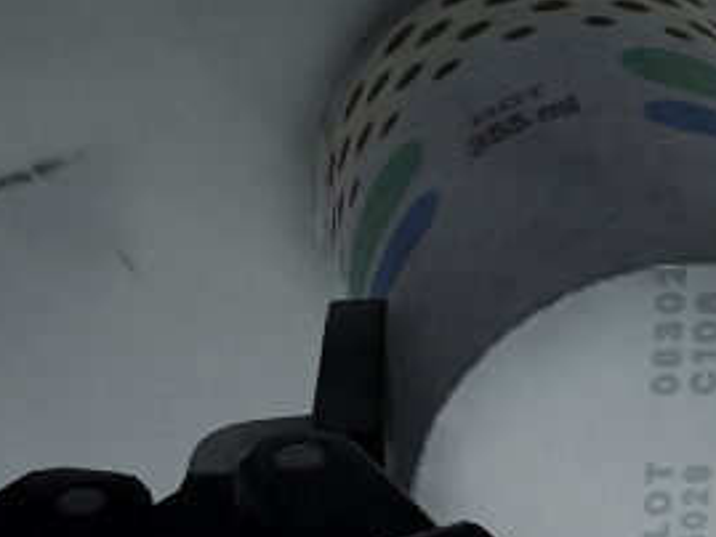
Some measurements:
How far away from the viewer does the spot at 320,128 sit?
(A) 24 centimeters
(B) 11 centimeters
(A) 24 centimeters
How far does the spot at 698,163 sit from the spot at 203,389?
(A) 22 centimeters
(B) 14 centimeters
(B) 14 centimeters
Looking at this photo, what's the depth of the spot at 698,163?
(A) 22 centimeters
(B) 15 centimeters
(B) 15 centimeters
Estimate the camera's range to the spot at 342,463.
(A) 6 centimeters
(B) 12 centimeters
(C) 22 centimeters
(D) 42 centimeters
(B) 12 centimeters
Going by depth from the camera, is the spot at 416,150 the nearer one relative to the spot at 304,192?
(A) Yes
(B) No
(A) Yes
depth from camera for the spot at 278,179
(A) 7 centimeters
(B) 13 centimeters
(C) 25 centimeters
(D) 4 centimeters
(C) 25 centimeters
